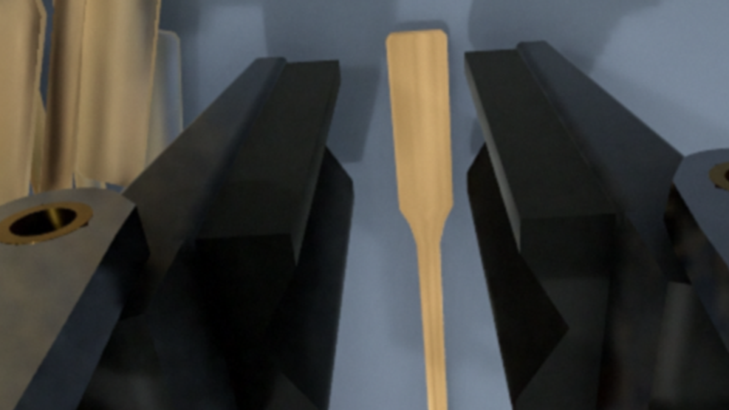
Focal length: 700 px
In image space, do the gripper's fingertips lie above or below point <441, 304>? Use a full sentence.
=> The gripper's fingertips appear above point <441, 304> in the picture.
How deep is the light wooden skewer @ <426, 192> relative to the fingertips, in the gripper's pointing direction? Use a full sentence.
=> The forward distance from the fingertips along the tool axis to the light wooden skewer @ <426, 192> is 0.6 centimetres.
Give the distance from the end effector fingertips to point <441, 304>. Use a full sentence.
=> Measured from the fingertips, point <441, 304> is 3.6 centimetres away.
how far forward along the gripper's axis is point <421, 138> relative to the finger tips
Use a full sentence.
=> The approach-axis offset between the TCP and point <421, 138> is 0.6 centimetres.
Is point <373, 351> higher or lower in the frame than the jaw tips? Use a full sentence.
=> Point <373, 351> is lower in the frame.
